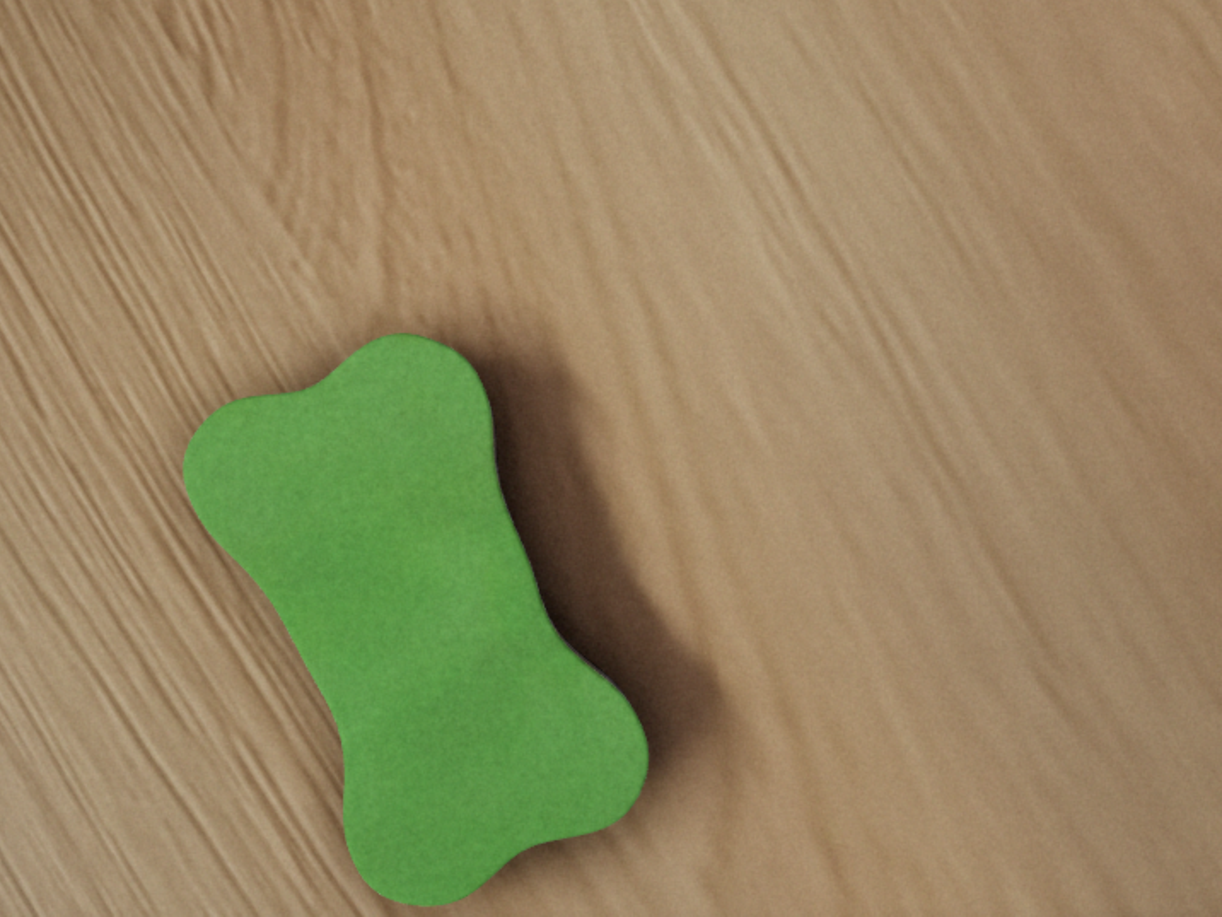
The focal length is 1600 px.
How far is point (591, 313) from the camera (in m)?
0.232
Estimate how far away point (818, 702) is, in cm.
23.2
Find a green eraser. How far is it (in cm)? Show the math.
Position in the image: (290, 489)
Edge pixels: (313, 385), (522, 850)
Apparent span = √((522 - 313)² + (850 - 385)²) = 510 px
Physical span ≈ 6.5 cm
Distance from the camera = focal length · physical span / apparent span = 1600 · 6.5 / 510 = 20.4 cm
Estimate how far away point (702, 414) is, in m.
0.233
